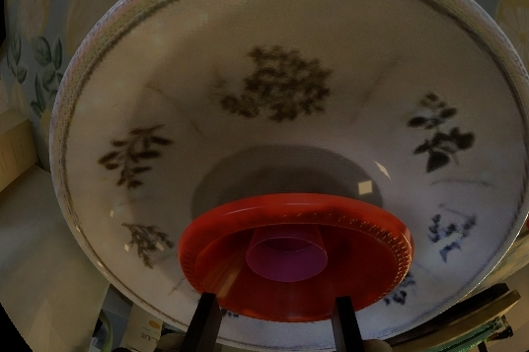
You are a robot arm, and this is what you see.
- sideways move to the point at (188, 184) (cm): left: 6
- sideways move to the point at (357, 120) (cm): right: 4
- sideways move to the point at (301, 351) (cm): right: 2
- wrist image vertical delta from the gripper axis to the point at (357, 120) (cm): up: 9
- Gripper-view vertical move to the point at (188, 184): up
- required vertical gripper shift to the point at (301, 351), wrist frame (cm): down: 17
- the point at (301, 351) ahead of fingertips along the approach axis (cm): 5
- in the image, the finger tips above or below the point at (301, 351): above
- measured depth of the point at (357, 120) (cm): 12
